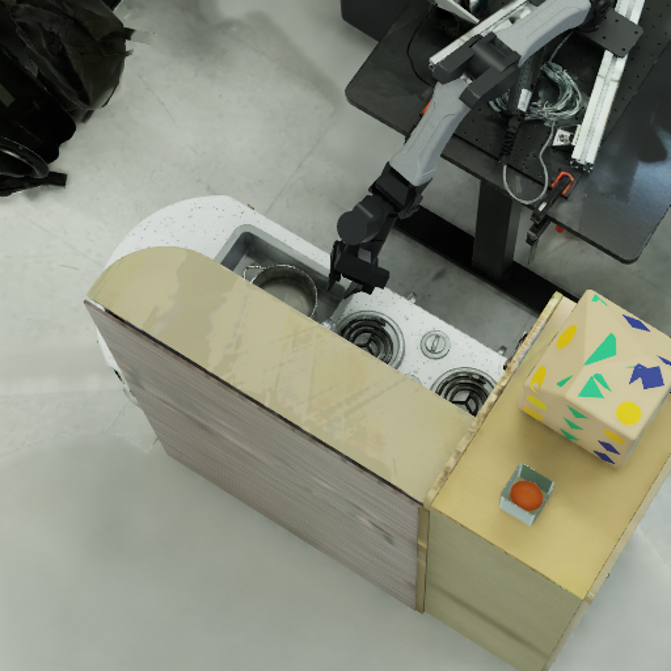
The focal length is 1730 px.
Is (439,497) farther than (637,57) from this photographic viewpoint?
No

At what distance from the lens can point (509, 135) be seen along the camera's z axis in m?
2.998

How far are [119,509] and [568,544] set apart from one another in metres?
1.332

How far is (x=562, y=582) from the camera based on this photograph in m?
2.502

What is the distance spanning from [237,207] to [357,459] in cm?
75.2

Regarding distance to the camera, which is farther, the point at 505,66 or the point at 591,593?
the point at 505,66

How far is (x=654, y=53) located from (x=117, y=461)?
4.562 ft

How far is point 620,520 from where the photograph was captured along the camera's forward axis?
2526 millimetres

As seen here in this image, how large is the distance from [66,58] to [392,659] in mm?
1391

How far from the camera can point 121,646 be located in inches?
137.99

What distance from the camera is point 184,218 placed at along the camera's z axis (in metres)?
3.175

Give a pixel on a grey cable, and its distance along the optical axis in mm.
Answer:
[560, 77], 3042 mm

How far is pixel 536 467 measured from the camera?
100.59 inches

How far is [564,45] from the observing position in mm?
3085

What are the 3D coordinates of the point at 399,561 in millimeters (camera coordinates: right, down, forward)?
(113, 403, 3093)

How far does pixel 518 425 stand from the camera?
257.6cm

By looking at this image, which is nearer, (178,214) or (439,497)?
(439,497)

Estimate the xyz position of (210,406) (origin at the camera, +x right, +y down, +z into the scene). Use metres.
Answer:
(-0.206, 0.117, 2.847)
